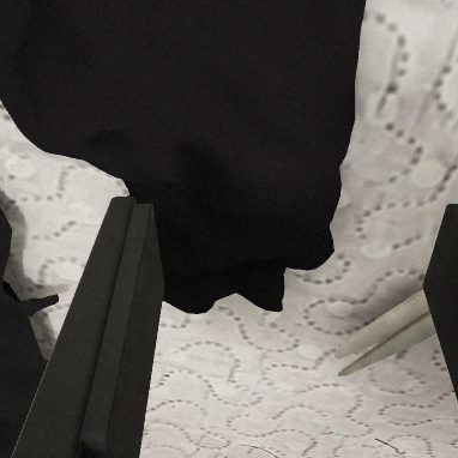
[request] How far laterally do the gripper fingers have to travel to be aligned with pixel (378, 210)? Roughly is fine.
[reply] right: 0.03 m
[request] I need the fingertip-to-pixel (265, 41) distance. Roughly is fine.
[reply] 0.04 m
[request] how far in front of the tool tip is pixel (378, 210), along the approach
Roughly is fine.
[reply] 0.04 m
